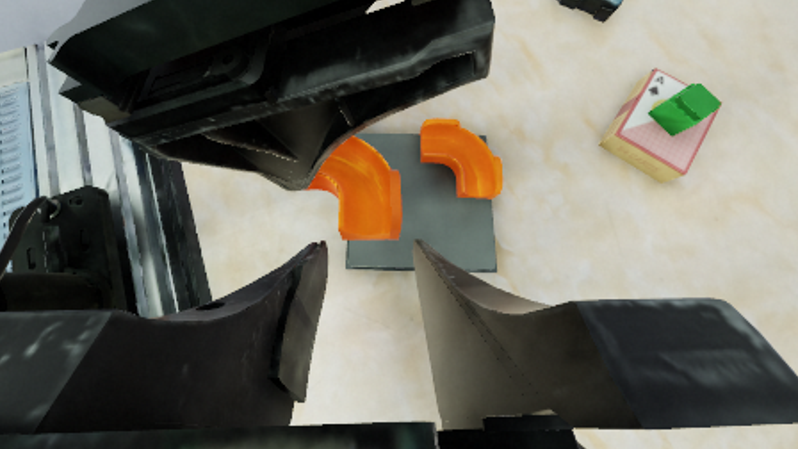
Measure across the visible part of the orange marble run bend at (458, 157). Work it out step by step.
Physical size ≈ 8.9 cm
Edges: (422, 123), (498, 195)
Size in the image = sqrt((498 - 422)^2 + (195 - 123)^2) = 105 px
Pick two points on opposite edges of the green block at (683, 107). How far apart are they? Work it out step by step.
Physical size ≈ 3.0 cm
Edges: (674, 94), (695, 124)
Size in the image = sqrt((695 - 674)^2 + (124 - 94)^2) = 37 px
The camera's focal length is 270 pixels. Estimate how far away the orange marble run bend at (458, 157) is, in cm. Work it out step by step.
Distance from the camera = focal length * physical size / size in the image = 270 * 8.9 / 105 = 22.9 cm
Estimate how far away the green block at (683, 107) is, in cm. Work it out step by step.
Distance from the camera = focal length * physical size / size in the image = 270 * 3.0 / 37 = 21.9 cm
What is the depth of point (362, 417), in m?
0.21
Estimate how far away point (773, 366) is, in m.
0.03
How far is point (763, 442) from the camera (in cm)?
20.8
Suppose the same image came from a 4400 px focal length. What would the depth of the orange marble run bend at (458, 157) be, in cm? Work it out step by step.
Distance from the camera = focal length * physical size / size in the image = 4400 * 8.9 / 105 = 373.0 cm
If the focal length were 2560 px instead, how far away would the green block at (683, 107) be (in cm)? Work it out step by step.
Distance from the camera = focal length * physical size / size in the image = 2560 * 3.0 / 37 = 207.6 cm
